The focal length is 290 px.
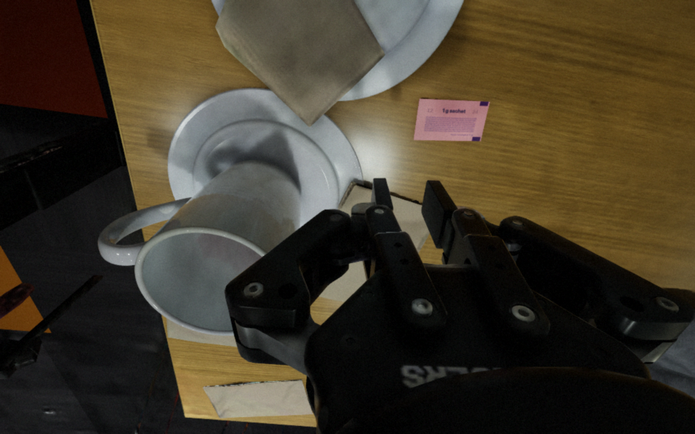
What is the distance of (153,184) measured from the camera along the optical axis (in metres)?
0.29

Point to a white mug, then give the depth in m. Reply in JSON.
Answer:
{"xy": [224, 211], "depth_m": 0.173}

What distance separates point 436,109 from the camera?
0.822 feet

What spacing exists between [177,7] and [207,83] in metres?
0.05

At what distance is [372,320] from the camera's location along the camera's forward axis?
78 mm

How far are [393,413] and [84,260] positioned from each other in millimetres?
1758

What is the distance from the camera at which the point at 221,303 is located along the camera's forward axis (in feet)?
0.71

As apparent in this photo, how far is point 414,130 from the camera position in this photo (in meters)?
0.26

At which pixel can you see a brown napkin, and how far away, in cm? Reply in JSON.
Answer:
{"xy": [300, 58], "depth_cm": 22.1}

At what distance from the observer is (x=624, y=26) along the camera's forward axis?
0.730 ft

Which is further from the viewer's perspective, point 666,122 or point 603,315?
point 666,122

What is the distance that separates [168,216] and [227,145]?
0.251 feet

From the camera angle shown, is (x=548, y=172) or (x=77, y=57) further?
(x=77, y=57)

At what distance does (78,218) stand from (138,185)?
4.233 ft

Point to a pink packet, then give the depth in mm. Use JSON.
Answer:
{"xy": [454, 122], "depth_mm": 256}

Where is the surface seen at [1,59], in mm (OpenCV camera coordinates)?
(-1075, -490, 907)

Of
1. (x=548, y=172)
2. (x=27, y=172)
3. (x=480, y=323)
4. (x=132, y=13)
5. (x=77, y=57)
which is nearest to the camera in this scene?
(x=480, y=323)

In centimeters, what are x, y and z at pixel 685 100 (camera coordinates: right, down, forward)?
(28.9, -10.0, 25.0)

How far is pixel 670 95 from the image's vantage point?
0.814ft

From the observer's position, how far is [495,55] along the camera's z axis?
232 mm
